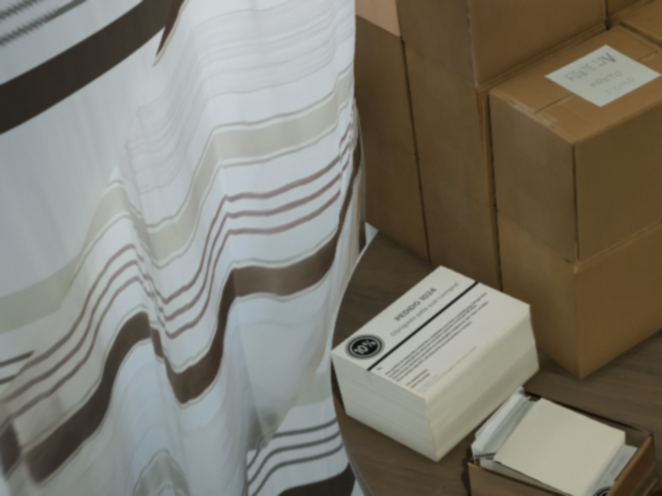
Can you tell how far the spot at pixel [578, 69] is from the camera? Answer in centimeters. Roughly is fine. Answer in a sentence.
The distance between the lens and the spot at pixel [578, 69] is 159 centimetres.
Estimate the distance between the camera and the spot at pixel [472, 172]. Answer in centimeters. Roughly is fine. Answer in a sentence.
The estimated depth of the spot at pixel [472, 172] from the camera is 166 centimetres.
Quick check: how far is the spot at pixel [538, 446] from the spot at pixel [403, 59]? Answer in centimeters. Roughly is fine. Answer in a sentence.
The spot at pixel [403, 59] lies at a distance from the spot at pixel [538, 446] of about 38 centimetres.
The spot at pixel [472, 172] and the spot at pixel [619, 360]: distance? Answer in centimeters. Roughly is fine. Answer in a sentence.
The distance from the spot at pixel [472, 172] to the spot at pixel [619, 360] is 22 centimetres.
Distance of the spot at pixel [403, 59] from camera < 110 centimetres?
Nope
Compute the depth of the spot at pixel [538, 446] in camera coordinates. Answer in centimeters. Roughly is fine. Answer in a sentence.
Along the camera's viewing axis, the spot at pixel [538, 446] is 152 centimetres out.
